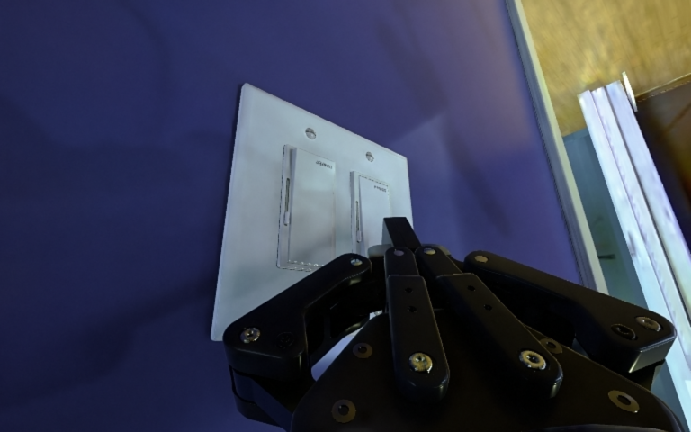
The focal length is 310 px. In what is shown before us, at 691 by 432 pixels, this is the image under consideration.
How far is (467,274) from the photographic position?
0.102 m

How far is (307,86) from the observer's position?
19.8 centimetres

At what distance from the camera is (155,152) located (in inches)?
5.13

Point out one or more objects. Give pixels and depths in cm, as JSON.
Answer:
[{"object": "light switch", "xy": [309, 238], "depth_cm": 15.7}]

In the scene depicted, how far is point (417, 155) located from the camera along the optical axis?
0.844 ft

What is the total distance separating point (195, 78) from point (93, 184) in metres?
0.069

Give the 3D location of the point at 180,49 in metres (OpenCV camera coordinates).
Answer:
(-0.079, -0.080, 0.151)

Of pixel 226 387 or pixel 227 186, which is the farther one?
pixel 227 186

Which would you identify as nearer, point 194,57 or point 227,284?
point 227,284

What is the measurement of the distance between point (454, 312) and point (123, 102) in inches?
5.87

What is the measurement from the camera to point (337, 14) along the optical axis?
0.241 m

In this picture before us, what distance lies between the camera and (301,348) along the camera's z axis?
7.9cm

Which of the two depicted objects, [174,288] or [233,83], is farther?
[233,83]

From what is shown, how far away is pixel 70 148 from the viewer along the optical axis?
11.3cm

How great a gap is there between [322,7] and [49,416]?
0.264 meters

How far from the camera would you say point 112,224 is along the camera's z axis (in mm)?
114

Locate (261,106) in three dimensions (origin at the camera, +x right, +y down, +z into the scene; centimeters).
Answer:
(-4.4, -5.7, 16.4)

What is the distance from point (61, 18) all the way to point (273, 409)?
16.3 cm
